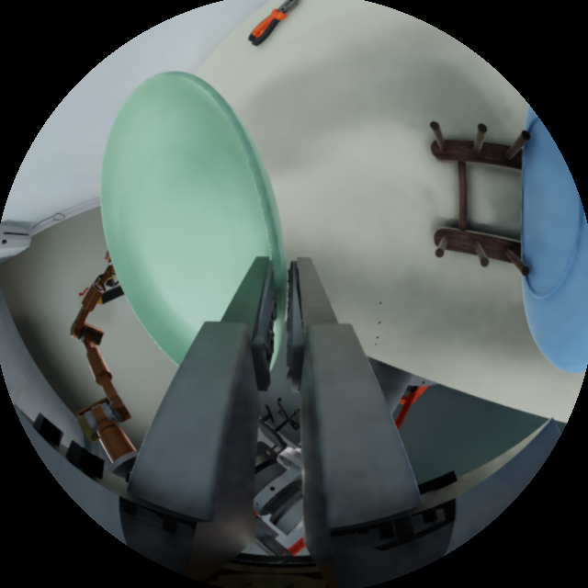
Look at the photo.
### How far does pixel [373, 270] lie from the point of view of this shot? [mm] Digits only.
283

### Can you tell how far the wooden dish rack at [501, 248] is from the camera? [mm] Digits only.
135

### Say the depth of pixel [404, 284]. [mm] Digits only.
256

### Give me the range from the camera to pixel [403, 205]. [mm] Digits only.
216

